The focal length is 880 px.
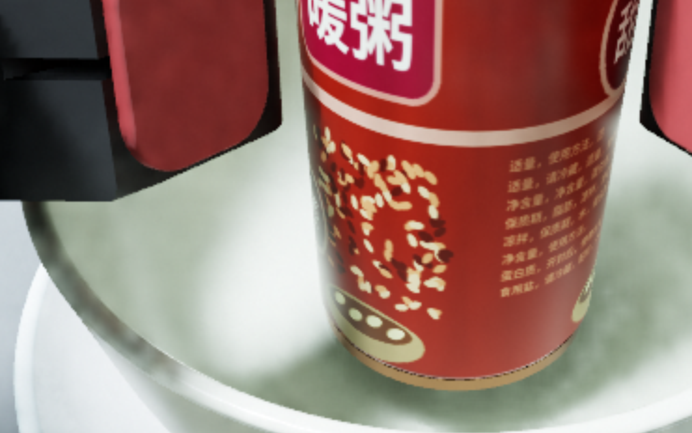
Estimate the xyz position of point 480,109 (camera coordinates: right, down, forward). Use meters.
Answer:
(0.021, -0.017, 0.134)

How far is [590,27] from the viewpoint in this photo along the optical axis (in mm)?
130

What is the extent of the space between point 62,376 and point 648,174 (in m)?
0.142

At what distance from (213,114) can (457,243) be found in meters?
0.046

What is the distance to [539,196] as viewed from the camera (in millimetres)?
147

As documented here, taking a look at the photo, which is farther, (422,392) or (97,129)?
(422,392)

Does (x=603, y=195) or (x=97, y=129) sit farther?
(x=603, y=195)

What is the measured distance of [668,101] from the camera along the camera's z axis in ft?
0.459

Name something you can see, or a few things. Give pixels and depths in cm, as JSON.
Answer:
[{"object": "red can", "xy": [528, 84], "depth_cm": 13.2}]

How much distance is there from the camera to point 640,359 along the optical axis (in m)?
0.192

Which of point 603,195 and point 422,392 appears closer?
point 603,195

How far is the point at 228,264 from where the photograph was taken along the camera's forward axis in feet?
0.704

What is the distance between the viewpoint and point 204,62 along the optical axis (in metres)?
0.133

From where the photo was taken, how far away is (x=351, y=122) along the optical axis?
5.74 inches

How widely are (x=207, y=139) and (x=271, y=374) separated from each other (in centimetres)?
7.7

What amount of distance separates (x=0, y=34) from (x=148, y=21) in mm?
18

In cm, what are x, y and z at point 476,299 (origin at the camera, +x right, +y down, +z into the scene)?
(2.4, 1.5, 15.9)

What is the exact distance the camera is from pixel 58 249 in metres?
0.137
